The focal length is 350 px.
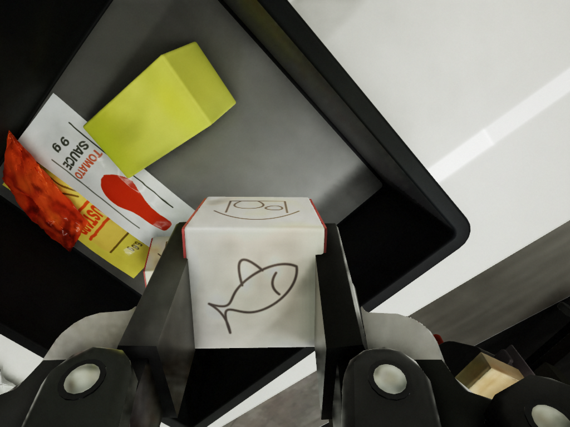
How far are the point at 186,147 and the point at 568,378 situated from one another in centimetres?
195.4

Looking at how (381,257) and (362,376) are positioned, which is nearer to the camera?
(362,376)

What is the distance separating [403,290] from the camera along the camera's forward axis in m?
0.208

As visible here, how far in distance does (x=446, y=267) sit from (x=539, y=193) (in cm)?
6.0

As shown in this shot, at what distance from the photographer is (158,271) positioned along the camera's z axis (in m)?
0.070

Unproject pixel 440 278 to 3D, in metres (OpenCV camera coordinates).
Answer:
(0.091, 0.038, 0.205)

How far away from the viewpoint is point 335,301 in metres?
0.063

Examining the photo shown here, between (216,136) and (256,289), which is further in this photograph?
(216,136)

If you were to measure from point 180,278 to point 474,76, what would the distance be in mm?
157

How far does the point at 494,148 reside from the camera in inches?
6.74

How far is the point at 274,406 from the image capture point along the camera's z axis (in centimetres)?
153.6

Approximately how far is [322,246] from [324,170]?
0.339 ft

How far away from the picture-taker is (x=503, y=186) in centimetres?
18.0

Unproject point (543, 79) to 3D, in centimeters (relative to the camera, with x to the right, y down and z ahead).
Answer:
(11.6, -6.1, 15.8)

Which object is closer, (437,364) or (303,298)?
(437,364)

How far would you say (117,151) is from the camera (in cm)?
16.0

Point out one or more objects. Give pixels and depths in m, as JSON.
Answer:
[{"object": "yellow block", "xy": [191, 82], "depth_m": 0.135}, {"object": "red wrapper", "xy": [65, 219], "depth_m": 0.174}]

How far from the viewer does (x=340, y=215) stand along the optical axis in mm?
183
